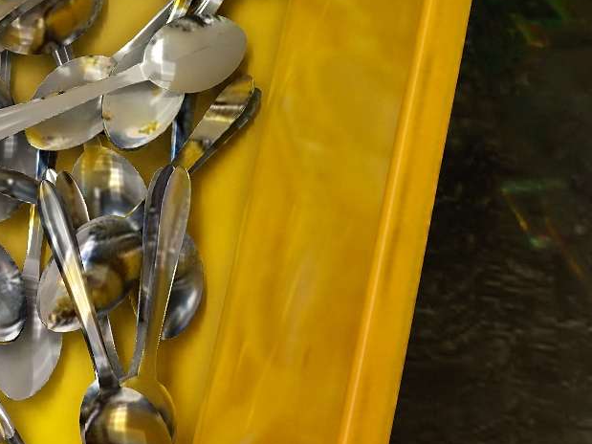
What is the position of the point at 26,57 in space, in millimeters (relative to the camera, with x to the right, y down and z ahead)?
(-145, -88, 824)

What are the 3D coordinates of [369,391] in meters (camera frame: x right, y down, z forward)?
(0.028, 0.064, 0.581)

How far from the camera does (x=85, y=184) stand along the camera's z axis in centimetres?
81.9

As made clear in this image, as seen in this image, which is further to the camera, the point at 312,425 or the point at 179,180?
the point at 179,180

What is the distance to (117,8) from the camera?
0.840 meters

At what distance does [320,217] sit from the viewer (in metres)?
0.679

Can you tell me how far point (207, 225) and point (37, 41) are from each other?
0.133 meters

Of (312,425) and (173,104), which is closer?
(312,425)

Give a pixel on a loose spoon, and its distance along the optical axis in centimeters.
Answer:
(114,275), 77.4 centimeters

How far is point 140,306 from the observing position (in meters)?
0.778

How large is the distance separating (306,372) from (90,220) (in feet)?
0.700

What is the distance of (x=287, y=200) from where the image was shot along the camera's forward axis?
746 millimetres

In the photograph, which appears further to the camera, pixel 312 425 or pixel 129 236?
pixel 129 236

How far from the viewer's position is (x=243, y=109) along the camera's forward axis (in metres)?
0.838

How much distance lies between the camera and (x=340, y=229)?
0.644m

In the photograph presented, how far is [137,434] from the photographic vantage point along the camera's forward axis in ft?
2.440

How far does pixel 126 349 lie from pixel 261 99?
157mm

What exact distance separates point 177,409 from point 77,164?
0.140m
